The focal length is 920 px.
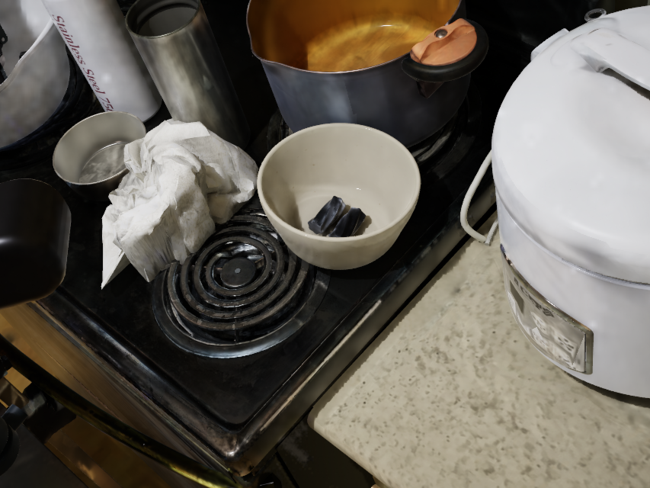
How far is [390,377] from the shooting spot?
878mm

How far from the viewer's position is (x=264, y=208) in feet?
2.79

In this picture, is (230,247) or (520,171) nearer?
(520,171)

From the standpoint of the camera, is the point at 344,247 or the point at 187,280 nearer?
the point at 344,247

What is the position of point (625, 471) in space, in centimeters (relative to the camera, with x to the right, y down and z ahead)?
(25.6, 19.3, 77.4)

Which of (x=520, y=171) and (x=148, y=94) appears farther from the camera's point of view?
(x=148, y=94)

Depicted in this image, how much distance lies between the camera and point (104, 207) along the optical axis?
1.04 m

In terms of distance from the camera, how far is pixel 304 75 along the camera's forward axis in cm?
88.6

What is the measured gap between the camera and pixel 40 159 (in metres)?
1.11

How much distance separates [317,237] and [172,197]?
0.533ft

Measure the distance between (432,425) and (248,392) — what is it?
0.567 feet

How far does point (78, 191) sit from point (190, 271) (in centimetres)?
16.5

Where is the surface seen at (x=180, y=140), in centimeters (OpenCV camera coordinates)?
(-14.8, -10.6, 94.8)

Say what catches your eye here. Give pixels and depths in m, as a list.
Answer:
- crumpled white cloth (180, 189): 0.892 m

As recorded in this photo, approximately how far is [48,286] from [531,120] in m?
0.48

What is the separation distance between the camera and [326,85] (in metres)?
0.89

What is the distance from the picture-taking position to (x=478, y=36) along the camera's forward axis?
0.84 meters

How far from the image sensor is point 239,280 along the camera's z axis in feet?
3.02
